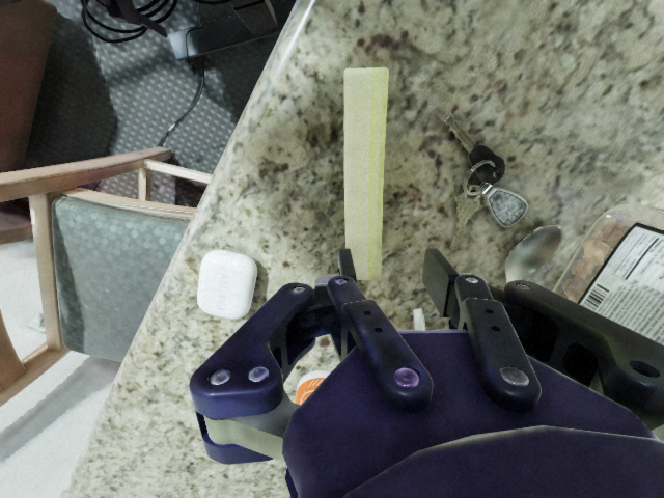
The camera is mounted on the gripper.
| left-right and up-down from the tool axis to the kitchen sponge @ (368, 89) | 1 centimetre to the left, then 9 centimetres up |
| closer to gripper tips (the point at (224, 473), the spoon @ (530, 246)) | the spoon @ (530, 246) |
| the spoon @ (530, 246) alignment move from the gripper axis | 13 centimetres to the right / 2 centimetres down |
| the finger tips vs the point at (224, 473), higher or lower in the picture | higher |
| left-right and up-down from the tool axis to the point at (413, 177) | 3 centimetres to the right / 4 centimetres up |
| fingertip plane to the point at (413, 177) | 8 centimetres |
